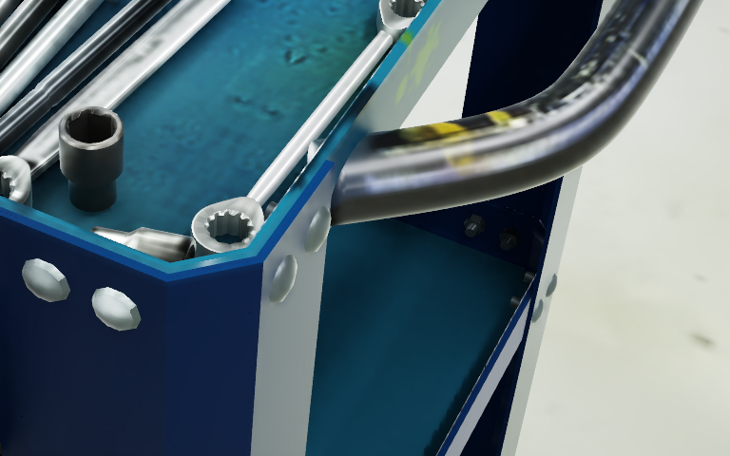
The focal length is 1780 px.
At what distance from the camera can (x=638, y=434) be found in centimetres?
143.8

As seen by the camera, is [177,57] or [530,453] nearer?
[177,57]

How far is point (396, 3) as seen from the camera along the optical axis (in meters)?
0.531

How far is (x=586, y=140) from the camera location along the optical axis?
0.483 m

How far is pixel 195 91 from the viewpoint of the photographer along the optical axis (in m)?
0.504

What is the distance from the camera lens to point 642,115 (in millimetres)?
1719

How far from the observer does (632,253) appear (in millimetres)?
1584

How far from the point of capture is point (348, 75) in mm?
505

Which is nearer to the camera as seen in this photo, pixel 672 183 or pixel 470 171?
pixel 470 171

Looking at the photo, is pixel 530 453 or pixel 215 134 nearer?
pixel 215 134

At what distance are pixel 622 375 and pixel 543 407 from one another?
79mm

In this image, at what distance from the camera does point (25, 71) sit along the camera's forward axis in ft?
1.609

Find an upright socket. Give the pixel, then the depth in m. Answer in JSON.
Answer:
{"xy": [88, 126], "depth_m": 0.460}

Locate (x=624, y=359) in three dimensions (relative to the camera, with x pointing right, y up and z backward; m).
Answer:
(0.217, -0.110, -1.493)

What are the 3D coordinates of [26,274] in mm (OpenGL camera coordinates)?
(-81, -11, -424)

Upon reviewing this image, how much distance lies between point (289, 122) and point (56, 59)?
0.070 metres

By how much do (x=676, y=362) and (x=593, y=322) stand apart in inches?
3.05

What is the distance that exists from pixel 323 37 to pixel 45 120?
0.088m
